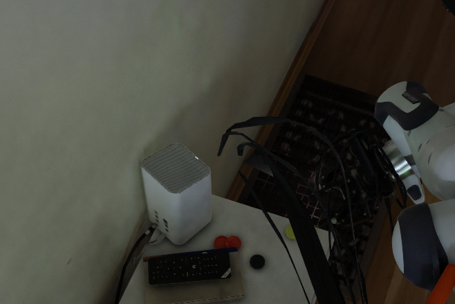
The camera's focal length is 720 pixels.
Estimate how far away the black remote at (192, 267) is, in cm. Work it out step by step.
True size ~ 15.9 cm
Edge pixels: (148, 271), (230, 265)
Size in the image = sqrt((230 - 148)**2 + (271 - 265)**2) = 82 px
Distance = focal length * true size / size in the image = 720 * 15.9 / 82 = 139.6 cm
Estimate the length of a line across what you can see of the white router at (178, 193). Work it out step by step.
True size ~ 13.4 cm
Edge pixels: (146, 199), (211, 189)
Size in the image = sqrt((211 - 146)**2 + (199 - 189)**2) = 66 px
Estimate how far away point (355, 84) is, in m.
2.60
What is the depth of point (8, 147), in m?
0.89
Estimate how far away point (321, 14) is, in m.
2.72
